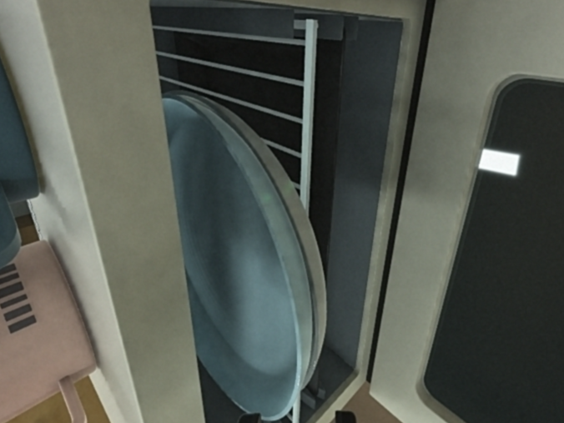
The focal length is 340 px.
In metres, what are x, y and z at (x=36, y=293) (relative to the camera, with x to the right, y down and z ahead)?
(-0.113, 0.036, 0.180)

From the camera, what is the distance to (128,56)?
0.083 m

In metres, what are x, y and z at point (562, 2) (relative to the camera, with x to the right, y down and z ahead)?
(0.109, -0.080, 0.108)

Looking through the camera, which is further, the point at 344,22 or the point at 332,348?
the point at 332,348

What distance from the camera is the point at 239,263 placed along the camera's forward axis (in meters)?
0.198

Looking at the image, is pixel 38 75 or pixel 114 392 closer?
pixel 38 75

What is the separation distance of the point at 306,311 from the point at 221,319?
0.124 m

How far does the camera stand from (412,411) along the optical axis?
256mm

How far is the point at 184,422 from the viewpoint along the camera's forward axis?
154 mm

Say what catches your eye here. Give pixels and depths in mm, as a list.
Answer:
- toaster oven wire rack [313, 30]: 122 mm

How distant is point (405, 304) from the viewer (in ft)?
0.736

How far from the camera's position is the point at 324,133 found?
167mm

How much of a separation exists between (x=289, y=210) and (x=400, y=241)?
105mm

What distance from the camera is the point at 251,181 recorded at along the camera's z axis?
0.130 m

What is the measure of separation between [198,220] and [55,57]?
0.159 metres

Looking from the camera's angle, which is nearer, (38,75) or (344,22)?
(38,75)

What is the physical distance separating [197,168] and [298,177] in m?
0.061

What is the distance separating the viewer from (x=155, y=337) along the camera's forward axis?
4.92 inches
